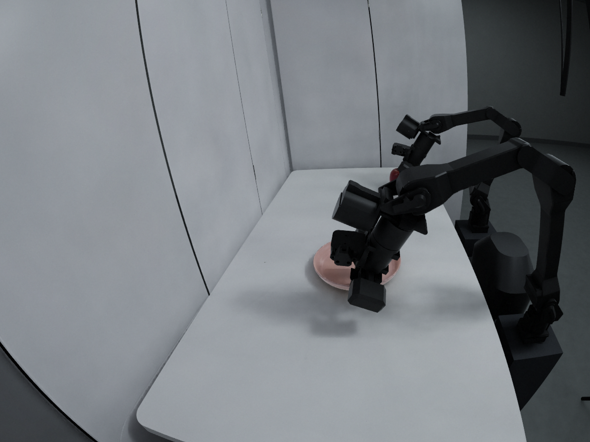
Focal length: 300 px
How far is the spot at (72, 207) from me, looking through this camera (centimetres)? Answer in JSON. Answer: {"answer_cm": 33.1}
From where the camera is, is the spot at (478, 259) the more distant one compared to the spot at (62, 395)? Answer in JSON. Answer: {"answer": true}
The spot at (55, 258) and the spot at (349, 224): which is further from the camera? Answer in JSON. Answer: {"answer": "spot at (349, 224)"}
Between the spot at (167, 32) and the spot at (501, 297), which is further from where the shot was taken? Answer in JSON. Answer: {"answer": "spot at (501, 297)"}
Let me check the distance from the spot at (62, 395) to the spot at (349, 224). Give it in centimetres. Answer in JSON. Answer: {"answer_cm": 50.5}
